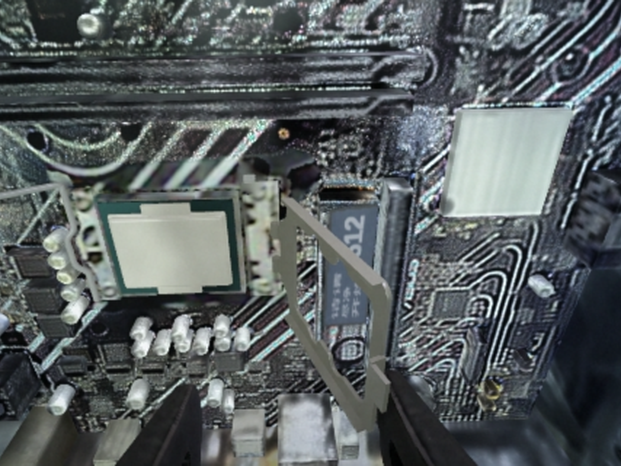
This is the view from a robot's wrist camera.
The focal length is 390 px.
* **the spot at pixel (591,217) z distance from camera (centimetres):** 13.7
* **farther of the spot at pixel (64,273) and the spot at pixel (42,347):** spot at pixel (42,347)
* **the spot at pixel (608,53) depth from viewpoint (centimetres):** 12.0
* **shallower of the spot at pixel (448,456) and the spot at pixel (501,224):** spot at pixel (448,456)
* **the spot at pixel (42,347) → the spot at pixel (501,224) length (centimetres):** 18.9
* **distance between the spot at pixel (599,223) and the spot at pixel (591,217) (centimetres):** 0.4
